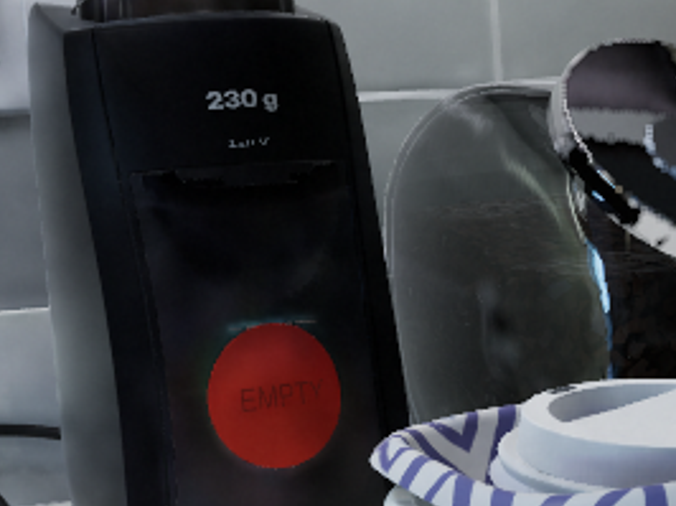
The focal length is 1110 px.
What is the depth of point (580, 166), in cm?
45.0
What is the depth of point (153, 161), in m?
0.383
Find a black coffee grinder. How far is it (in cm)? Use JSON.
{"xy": [207, 291], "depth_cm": 38.0}
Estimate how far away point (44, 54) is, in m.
0.422
